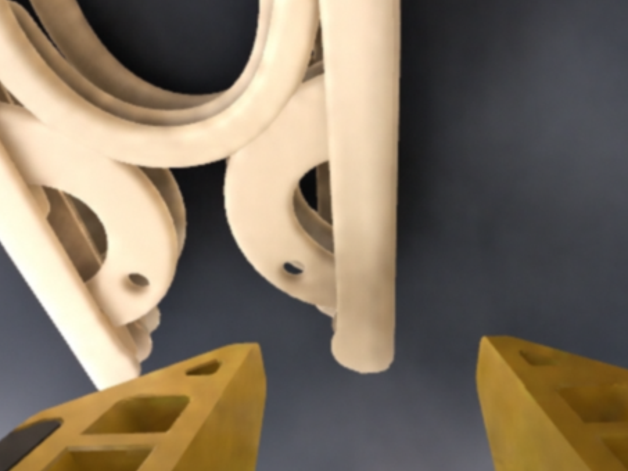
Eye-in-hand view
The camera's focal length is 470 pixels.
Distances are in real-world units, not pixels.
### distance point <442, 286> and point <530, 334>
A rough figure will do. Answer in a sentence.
The real-world distance between point <442, 286> and point <530, 334> is approximately 0.03 metres.

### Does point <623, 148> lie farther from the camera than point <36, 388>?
No

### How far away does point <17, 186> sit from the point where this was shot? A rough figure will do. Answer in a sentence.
Point <17, 186> appears at a camera distance of 0.08 metres.

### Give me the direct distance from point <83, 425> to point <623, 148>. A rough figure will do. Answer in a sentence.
The actual distance between point <83, 425> and point <623, 148> is close to 0.11 metres.

